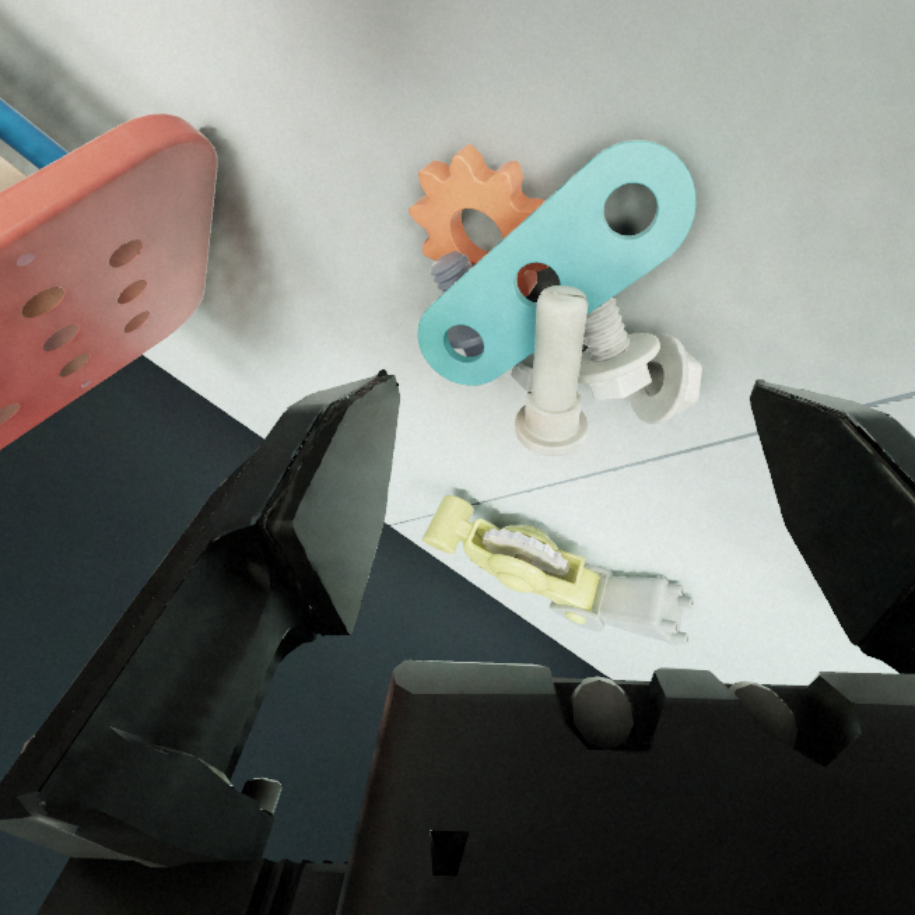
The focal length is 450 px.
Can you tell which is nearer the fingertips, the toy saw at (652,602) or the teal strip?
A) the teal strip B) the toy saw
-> A
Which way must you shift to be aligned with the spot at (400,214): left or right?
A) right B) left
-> B
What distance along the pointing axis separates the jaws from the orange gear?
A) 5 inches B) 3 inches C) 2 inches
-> B
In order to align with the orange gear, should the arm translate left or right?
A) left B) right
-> A
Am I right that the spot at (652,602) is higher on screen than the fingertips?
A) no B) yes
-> A
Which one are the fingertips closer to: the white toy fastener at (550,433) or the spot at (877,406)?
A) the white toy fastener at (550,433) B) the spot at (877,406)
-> A
